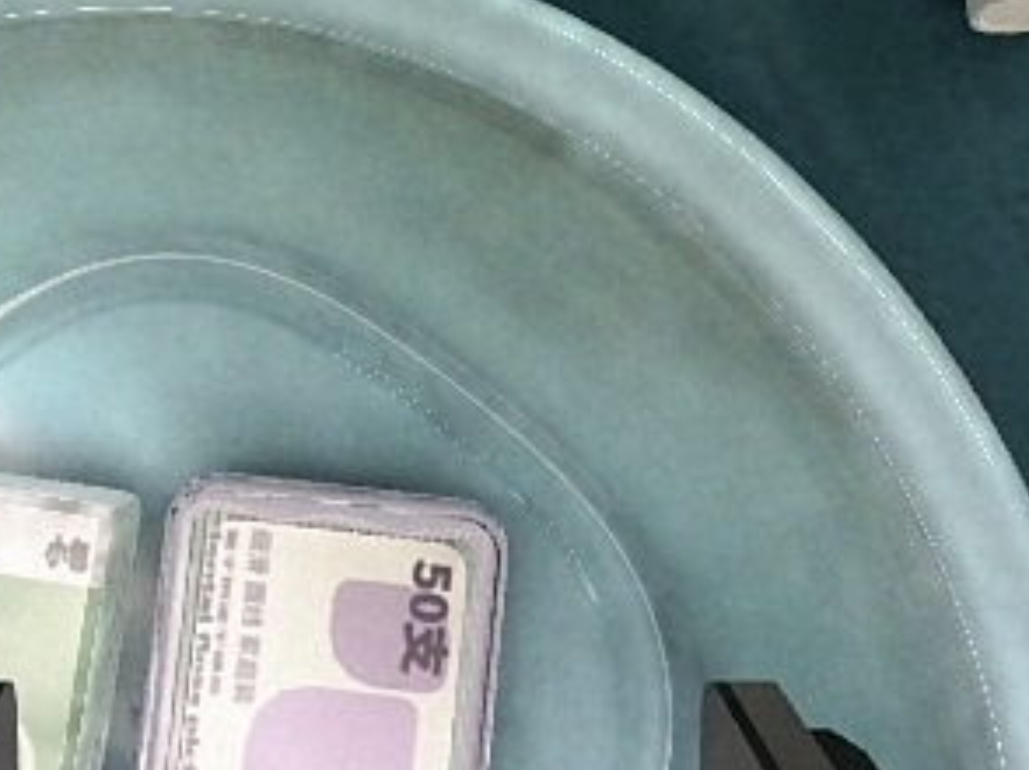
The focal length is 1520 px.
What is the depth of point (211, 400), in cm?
28.1
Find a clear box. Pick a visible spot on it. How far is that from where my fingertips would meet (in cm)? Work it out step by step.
Where the fingertips would meet: pixel (358, 756), depth: about 16.4 cm
Clear box: pixel (316, 666), depth: about 25.0 cm
Ahead = object depth - fingertip depth = 25.0 - 16.4 = 8.6 cm
Right of the fingertips: about -0.6 cm
Down from the fingertips: about 1.6 cm
Straight-line distance = sqrt(ahead^2 + right^2 + down^2) = sqrt(8.6^2 + (-0.6)^2 + 1.6^2) = 8.8 cm
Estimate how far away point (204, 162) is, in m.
0.256
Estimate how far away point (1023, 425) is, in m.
0.276
